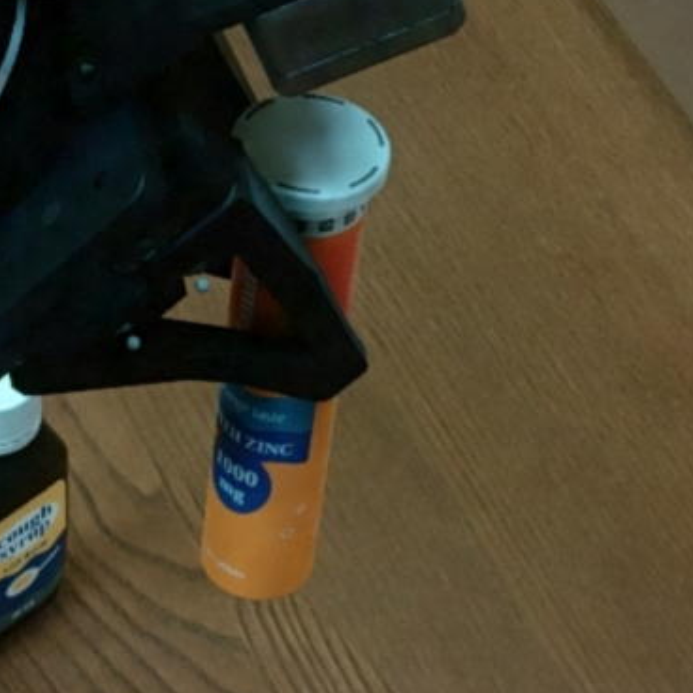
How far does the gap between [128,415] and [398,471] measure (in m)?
0.092

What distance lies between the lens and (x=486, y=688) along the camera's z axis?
98.1cm

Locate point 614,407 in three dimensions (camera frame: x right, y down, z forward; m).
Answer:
(0.092, 0.021, 1.068)

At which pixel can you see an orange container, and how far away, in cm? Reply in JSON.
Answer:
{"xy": [251, 550], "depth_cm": 73.8}

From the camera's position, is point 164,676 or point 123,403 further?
point 123,403

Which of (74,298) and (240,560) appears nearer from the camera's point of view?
(74,298)

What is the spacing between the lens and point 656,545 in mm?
1028

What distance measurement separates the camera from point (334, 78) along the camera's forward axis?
2.009 ft

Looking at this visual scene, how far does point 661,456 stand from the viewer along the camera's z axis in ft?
3.460

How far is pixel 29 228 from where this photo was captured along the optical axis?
0.615 m

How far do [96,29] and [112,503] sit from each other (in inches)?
16.49

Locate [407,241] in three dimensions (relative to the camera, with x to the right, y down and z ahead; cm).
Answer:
(2.2, -3.7, 111.4)

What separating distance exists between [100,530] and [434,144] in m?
0.224

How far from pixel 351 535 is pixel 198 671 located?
0.076 meters

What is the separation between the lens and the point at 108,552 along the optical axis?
100.4cm

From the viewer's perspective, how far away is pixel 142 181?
0.596 m

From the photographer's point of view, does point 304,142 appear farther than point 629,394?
No

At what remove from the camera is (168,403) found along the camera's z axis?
3.447 ft
